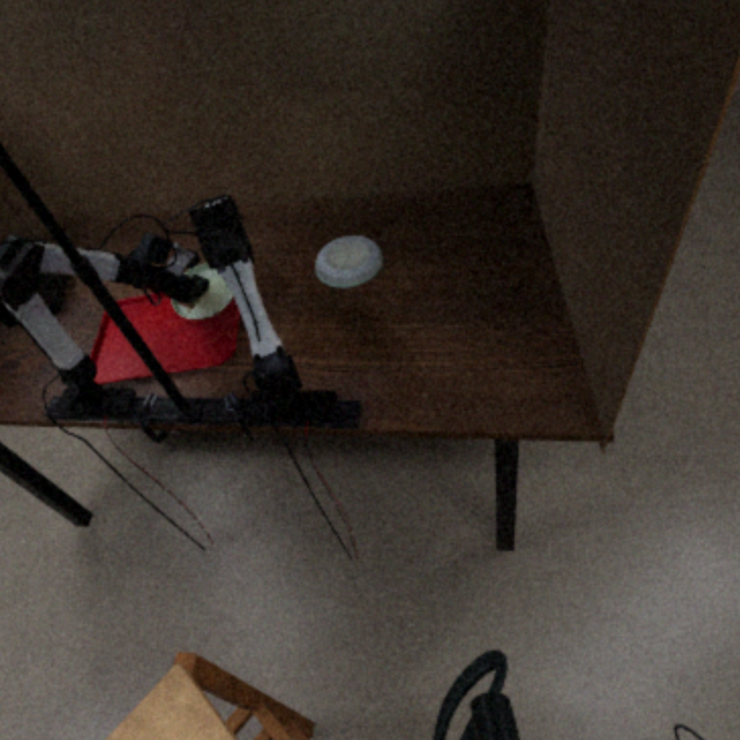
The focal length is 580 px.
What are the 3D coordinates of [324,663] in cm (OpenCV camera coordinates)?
(-13.6, 82.0, 168.6)

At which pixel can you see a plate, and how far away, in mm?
[342,267], 1511 mm

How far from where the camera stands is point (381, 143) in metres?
1.581

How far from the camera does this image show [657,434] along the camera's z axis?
1.932 meters

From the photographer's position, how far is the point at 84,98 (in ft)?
5.107

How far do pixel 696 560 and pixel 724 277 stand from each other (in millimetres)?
1119

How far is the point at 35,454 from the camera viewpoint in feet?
7.543

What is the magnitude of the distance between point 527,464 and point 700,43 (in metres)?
1.469

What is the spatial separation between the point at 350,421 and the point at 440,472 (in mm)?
816

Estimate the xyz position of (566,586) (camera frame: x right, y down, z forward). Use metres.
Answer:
(0.543, 0.598, 1.709)

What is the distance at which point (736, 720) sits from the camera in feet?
4.860

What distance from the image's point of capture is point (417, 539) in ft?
6.076

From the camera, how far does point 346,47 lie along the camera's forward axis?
54.30 inches

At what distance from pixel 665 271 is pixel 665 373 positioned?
1415mm

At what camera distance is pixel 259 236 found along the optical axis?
169.9 centimetres

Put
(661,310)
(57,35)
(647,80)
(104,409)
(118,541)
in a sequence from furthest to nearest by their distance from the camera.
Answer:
(661,310) > (118,541) > (57,35) > (104,409) > (647,80)

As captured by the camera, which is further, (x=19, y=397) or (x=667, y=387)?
(x=667, y=387)

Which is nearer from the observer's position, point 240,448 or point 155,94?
point 155,94
